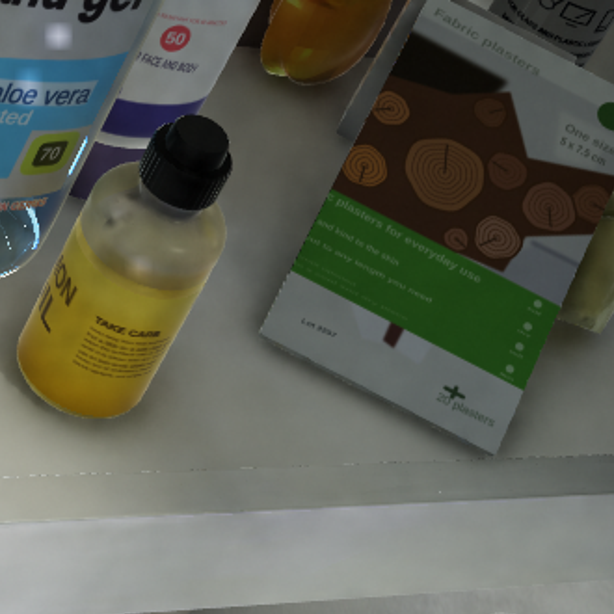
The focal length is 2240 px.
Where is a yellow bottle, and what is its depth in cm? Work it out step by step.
Location: (73, 345)
Edges: (56, 263), (180, 328)
Span in the image = √((180 - 56)² + (328 - 263)²) = 140 px
Physical span ≈ 4.6 cm
Distance from the camera = focal length × physical span / span in the image = 2240 × 4.6 / 140 = 73.6 cm
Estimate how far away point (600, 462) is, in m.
0.833
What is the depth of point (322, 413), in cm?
80.0
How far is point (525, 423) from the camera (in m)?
0.835
